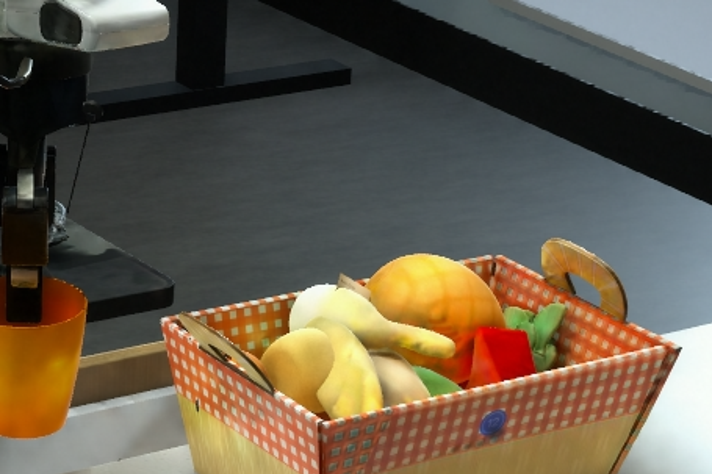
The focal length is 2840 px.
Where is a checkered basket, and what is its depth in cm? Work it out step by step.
Pixel: (537, 452)
Opposite edges: (189, 447), (682, 350)
Size in the image = √((682 − 189)² + (447 − 350)²) = 502 px
Real size ≈ 30.8 cm
Distance = focal length × real size / size in the image = 2840 × 30.8 / 502 = 174.2 cm
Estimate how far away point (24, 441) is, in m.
1.97
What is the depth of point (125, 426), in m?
2.02
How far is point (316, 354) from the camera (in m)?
1.71
